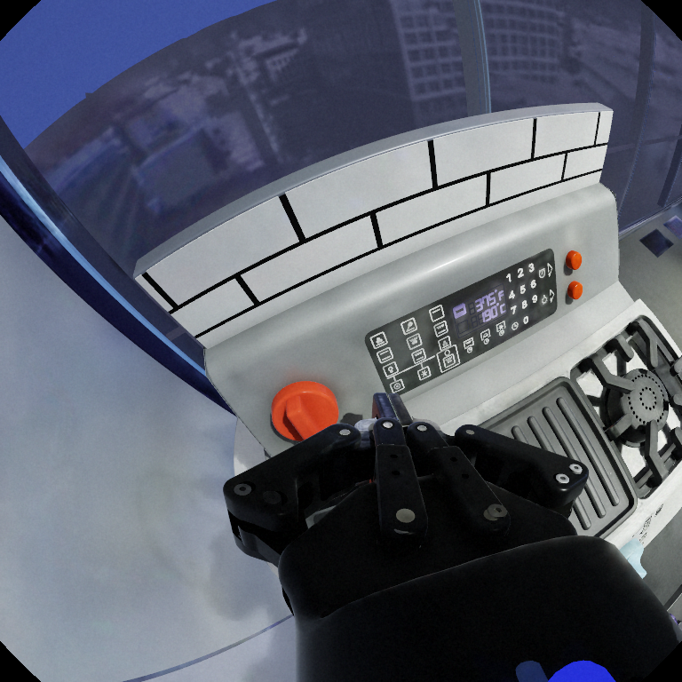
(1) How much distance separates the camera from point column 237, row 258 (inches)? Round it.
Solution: Approx. 6 in.
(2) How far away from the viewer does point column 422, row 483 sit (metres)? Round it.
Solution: Approx. 0.09 m.
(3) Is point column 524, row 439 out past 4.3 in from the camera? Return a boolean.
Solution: True
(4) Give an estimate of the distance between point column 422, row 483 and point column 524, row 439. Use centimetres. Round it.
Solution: Approx. 13 cm.
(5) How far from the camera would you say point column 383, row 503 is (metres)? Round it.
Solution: Approx. 0.07 m.
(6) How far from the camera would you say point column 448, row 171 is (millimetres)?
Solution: Approx. 149 mm.
